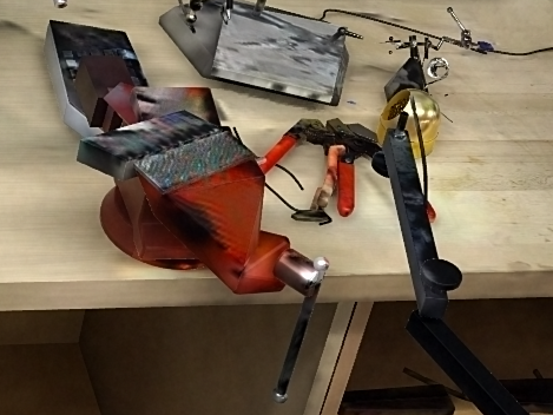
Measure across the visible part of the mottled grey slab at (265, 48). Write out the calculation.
True size ≈ 14.2 cm
Endpoints: (219, 38), (339, 65)
Apparent size = √((339 − 219)² + (65 − 38)²) = 123 px
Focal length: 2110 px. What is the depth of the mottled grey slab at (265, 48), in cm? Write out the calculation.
Depth = focal length × true size ÷ apparent size = 2110 × 14.2 ÷ 123 = 243.6 cm
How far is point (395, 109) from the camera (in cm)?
237.1
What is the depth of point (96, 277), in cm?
210.5
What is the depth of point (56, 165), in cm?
224.2
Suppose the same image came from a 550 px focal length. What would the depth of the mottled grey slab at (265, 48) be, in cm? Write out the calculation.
Depth = focal length × true size ÷ apparent size = 550 × 14.2 ÷ 123 = 63.5 cm
